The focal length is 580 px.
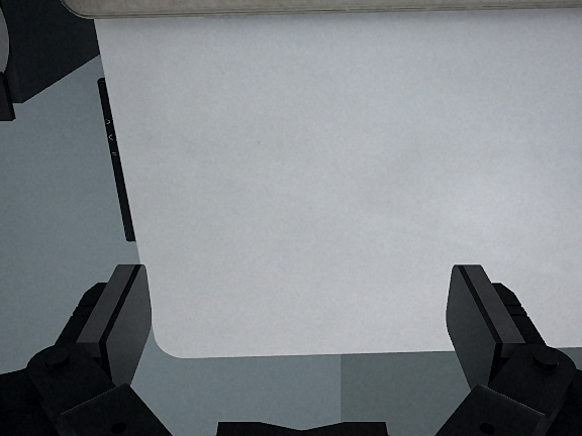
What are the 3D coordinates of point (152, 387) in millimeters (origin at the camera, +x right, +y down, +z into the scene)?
(-386, 470, 1613)

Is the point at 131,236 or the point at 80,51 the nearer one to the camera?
the point at 131,236

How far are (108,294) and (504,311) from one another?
0.096 metres

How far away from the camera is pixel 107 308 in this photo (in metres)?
0.139

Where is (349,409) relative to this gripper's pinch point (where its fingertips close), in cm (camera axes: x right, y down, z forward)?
(16.3, 52.5, 147.7)

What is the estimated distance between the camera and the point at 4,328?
5.006 ft

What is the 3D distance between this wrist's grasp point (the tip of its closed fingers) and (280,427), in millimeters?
67

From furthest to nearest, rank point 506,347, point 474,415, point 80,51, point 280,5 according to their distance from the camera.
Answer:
point 80,51 > point 280,5 > point 506,347 > point 474,415

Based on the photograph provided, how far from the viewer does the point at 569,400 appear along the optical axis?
11.7cm

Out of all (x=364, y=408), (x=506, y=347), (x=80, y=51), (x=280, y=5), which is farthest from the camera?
(x=364, y=408)

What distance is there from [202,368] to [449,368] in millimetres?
672

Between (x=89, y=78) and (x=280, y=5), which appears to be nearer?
(x=280, y=5)

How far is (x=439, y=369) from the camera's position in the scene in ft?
5.194

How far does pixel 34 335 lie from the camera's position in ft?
5.039

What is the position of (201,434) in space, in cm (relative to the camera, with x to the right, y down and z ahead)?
(-26.0, 63.2, 169.2)

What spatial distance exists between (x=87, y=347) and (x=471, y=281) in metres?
0.095

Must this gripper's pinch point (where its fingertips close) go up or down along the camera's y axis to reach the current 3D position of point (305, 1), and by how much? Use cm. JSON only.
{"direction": "up", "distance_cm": 17.5}

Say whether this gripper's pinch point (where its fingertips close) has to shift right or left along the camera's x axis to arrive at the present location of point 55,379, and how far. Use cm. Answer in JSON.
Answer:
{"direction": "left", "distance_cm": 4.9}

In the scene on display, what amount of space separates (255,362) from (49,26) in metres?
1.134

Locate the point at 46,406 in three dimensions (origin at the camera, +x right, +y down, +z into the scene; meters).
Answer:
(-0.046, 0.036, 0.110)

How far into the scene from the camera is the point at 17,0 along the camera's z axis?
0.555 m

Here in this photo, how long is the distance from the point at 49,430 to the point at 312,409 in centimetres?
161.2

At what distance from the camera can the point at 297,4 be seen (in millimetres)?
420

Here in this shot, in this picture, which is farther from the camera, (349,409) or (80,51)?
(349,409)

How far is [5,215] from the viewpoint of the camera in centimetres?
137.9

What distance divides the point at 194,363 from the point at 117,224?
0.451m

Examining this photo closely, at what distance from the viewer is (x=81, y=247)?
1418 mm
